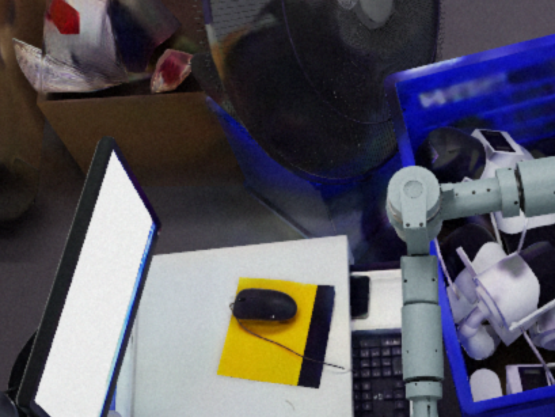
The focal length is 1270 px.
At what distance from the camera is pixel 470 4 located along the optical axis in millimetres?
3452

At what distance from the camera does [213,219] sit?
3303 mm

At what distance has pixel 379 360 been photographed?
7.409ft

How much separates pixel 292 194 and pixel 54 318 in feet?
4.235

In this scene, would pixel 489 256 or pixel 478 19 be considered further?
pixel 478 19

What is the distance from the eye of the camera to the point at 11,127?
3.316m

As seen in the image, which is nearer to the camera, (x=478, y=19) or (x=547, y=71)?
(x=547, y=71)

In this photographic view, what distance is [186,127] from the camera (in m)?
3.088

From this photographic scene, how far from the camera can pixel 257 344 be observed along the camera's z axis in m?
2.259

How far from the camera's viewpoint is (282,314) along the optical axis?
2.251 m

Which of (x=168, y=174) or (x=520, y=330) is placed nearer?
(x=520, y=330)

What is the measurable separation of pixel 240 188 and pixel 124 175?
133.3 cm

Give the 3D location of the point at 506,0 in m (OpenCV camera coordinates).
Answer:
(0.618, -0.559, 3.435)

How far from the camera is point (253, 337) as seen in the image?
7.436ft

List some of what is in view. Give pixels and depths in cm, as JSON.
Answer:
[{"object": "monitor", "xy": [102, 306], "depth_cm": 197.8}]

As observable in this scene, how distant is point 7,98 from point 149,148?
415 mm

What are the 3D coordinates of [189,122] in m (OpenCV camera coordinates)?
(-0.212, -0.206, 3.069)

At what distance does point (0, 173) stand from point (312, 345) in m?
1.350
